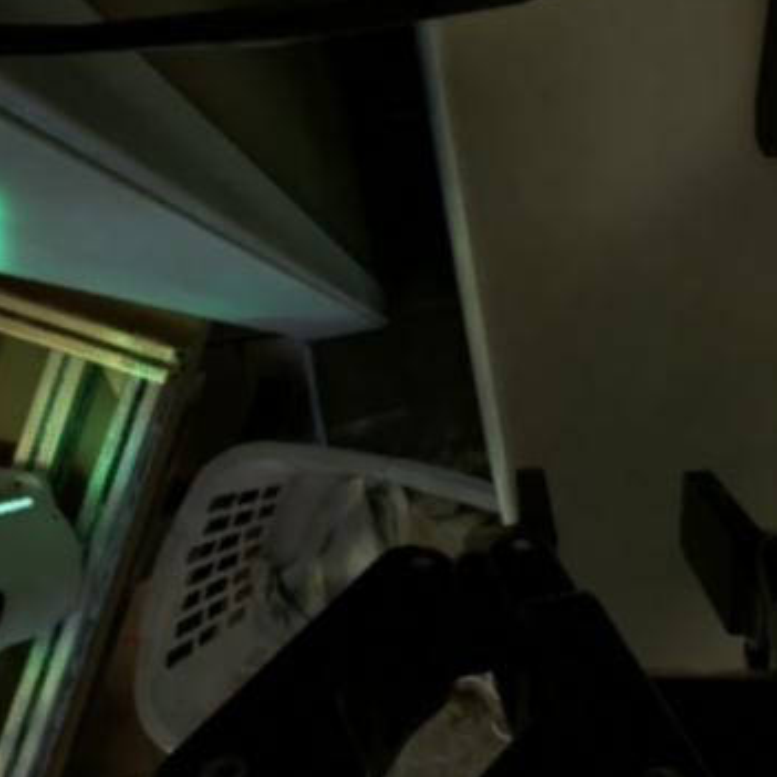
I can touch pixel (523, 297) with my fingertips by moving 1.7cm to the left, 3.6cm up and 10.4cm forward.
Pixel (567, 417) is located 9.2cm from the end effector's fingertips.
